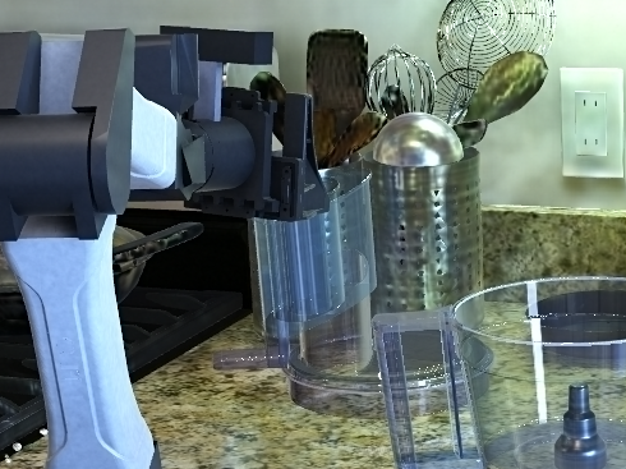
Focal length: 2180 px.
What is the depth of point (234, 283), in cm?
235.2
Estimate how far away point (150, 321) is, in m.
2.25
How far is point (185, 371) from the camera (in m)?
2.15
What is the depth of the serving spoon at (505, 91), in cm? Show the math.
Physical span ≈ 5.2 cm
Edges: (485, 71), (521, 107)
Span in pixels = √((521 - 485)² + (107 - 71)²) = 51 px
Depth = focal length × physical span / span in pixels = 2180 × 5.2 / 51 = 222.3 cm
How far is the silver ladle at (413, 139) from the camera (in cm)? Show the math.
Physical span ≈ 7.9 cm
Edges: (375, 139), (458, 139)
Span in pixels = 458 - 375 = 83 px
Depth = focal length × physical span / span in pixels = 2180 × 7.9 / 83 = 207.5 cm
